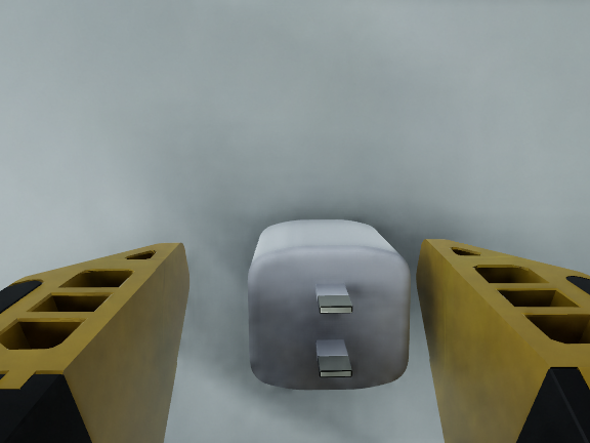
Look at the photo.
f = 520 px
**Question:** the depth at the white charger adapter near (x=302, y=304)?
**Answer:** 0.114m.

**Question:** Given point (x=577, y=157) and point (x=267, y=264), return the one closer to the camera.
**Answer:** Point (x=267, y=264).

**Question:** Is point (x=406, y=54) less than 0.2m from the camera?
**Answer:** Yes.

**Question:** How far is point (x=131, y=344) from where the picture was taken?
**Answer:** 0.094m.

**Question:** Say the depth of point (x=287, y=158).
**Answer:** 0.152m.

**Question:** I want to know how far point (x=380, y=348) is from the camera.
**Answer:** 0.115m.

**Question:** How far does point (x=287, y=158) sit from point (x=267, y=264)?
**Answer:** 0.049m.

